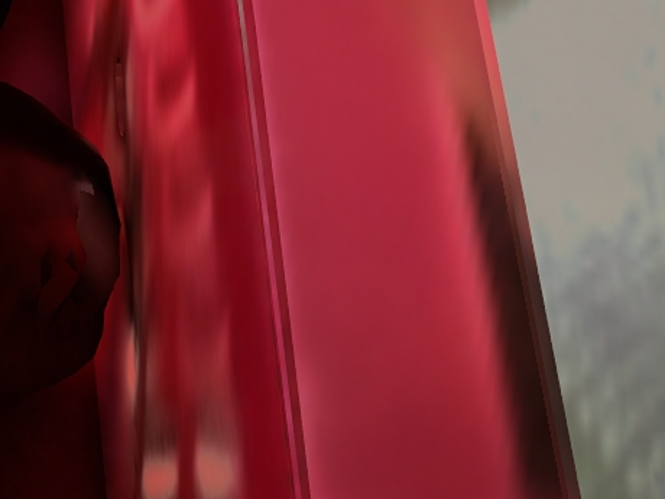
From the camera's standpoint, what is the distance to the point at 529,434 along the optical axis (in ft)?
0.937

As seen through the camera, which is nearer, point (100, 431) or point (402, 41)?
point (402, 41)

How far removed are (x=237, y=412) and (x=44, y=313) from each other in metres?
0.047

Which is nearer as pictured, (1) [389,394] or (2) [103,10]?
(1) [389,394]

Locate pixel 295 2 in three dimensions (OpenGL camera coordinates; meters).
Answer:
(-0.004, 0.029, -0.299)

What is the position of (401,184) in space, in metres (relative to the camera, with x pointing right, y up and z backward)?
(0.008, 0.008, -0.293)

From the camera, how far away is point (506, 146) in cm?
29.7

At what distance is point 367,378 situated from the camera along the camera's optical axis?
11.23 inches

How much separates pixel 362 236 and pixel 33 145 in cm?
6.8

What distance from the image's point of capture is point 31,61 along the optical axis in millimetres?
395

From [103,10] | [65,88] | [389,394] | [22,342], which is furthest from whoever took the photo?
[65,88]

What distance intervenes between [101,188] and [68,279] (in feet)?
0.051

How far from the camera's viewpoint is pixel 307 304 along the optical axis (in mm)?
287

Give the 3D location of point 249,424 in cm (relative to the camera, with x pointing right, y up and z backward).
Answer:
(-1.0, -2.1, -29.8)

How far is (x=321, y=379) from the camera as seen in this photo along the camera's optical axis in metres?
0.284

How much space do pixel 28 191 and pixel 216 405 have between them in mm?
44

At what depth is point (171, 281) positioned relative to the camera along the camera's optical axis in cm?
33.3

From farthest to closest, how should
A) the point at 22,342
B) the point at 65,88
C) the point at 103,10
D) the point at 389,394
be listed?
the point at 65,88
the point at 103,10
the point at 22,342
the point at 389,394

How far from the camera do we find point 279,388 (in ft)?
0.937

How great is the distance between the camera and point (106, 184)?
352 millimetres

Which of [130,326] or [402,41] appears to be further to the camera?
[130,326]
